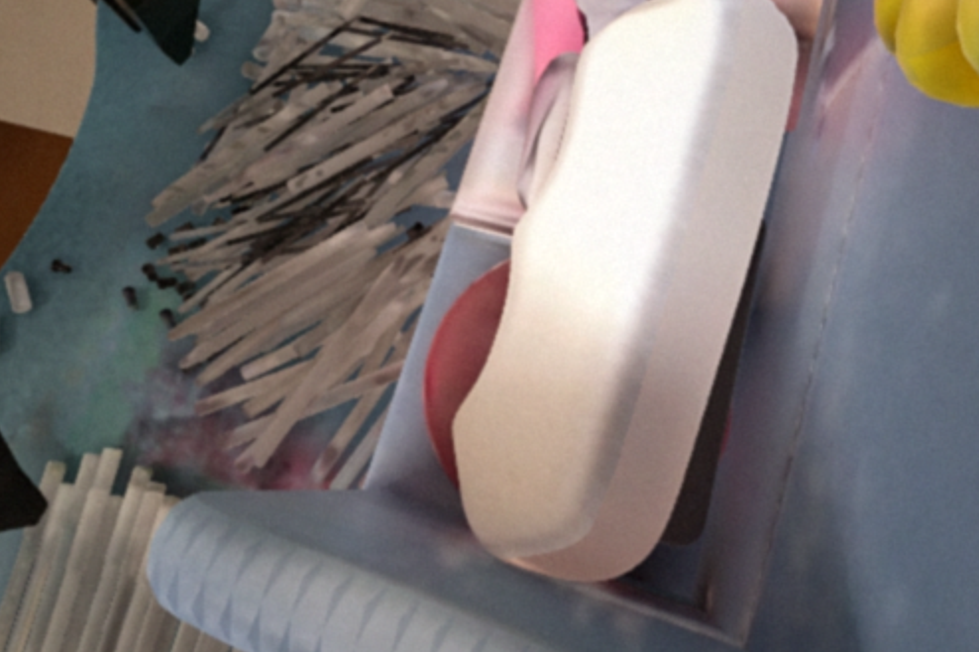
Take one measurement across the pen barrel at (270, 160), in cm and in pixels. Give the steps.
Physical span ≈ 12.6 cm
Edges: (206, 199), (390, 90)
Span in pixels = √((390 − 206)² + (199 − 90)²) = 214 px
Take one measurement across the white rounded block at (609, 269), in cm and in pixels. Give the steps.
Physical span ≈ 6.1 cm
Edges: (511, 249), (752, 300)
Span in pixels = √((752 − 511)² + (300 − 249)²) = 246 px
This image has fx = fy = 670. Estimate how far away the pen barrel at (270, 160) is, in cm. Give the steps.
Distance = focal length × physical span / span in pixels = 670 × 12.6 / 214 = 39.4 cm
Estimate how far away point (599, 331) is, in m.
0.146
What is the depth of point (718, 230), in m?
0.142
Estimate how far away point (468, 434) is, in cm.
16.1
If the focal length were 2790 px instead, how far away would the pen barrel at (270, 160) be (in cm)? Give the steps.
Distance = focal length × physical span / span in pixels = 2790 × 12.6 / 214 = 164.3 cm
